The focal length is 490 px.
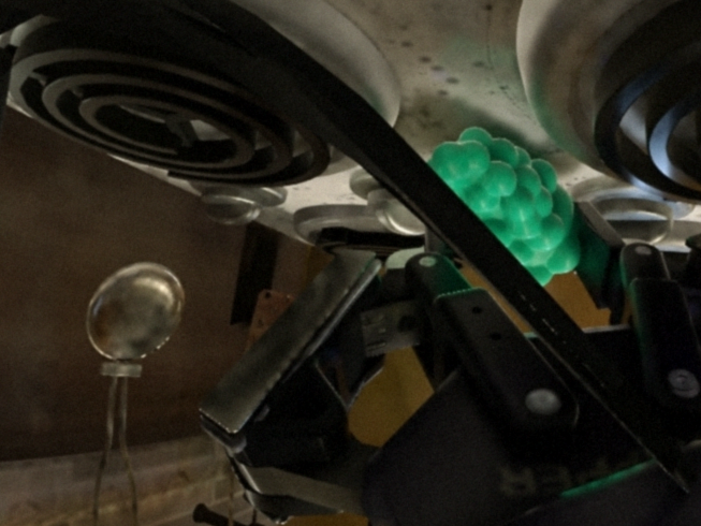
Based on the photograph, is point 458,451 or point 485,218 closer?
point 458,451

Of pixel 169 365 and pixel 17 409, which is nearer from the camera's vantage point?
pixel 17 409

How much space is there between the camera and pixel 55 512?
6.90 inches

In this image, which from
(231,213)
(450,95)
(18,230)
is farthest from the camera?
(231,213)

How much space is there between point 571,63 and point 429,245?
69 millimetres

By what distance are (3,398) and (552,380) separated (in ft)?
0.729

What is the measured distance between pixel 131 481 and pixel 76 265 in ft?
0.343

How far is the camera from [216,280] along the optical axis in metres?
0.319

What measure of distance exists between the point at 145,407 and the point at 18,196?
5.49 inches

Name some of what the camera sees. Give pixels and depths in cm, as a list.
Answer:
- hanging spoon [125,317]: 18.4 cm

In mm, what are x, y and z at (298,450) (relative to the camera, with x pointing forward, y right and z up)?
(78, -9, -31)

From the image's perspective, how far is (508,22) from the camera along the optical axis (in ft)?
0.276

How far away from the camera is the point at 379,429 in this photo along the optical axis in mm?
380

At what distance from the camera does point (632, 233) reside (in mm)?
165

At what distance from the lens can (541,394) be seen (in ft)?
0.231

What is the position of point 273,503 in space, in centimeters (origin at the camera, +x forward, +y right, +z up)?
(8.5, -1.6, -4.6)

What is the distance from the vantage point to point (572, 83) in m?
0.082

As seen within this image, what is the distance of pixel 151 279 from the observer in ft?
0.607
